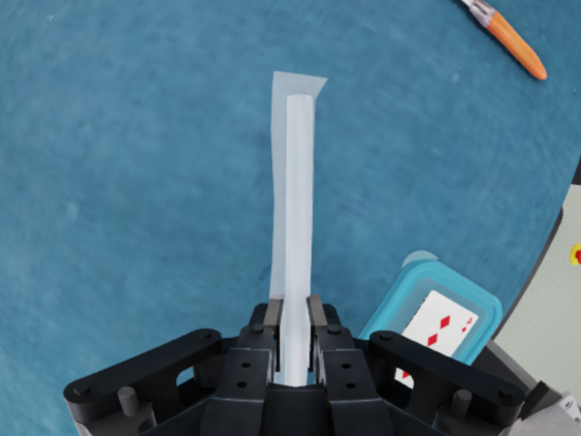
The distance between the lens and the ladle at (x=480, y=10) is 18.3 cm.
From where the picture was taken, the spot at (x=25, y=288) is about 22.7 cm away.
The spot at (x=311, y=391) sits 7.7 cm from the camera.
